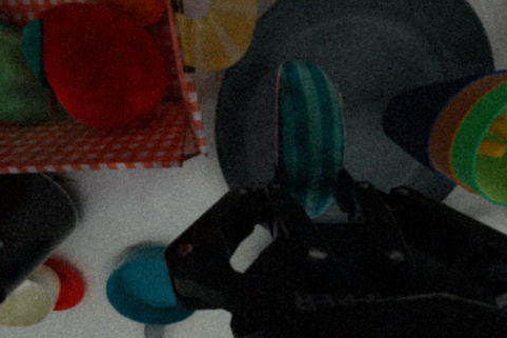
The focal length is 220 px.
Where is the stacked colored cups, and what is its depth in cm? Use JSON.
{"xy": [411, 119], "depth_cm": 16.8}
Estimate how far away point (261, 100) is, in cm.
21.2
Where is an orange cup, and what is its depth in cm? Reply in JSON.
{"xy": [447, 126], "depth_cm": 13.5}
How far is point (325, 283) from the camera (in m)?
0.070
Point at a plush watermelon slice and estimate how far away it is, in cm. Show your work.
Position in the image: (301, 154)
Endpoints: (275, 139), (345, 139)
Span in the image = 345 - 275 = 70 px
True span ≈ 4.5 cm
Depth = focal length * true span / span in the image = 220 * 4.5 / 70 = 14.1 cm
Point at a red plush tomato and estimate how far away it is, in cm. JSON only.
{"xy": [123, 65], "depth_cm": 13.1}
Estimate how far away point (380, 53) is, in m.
0.201
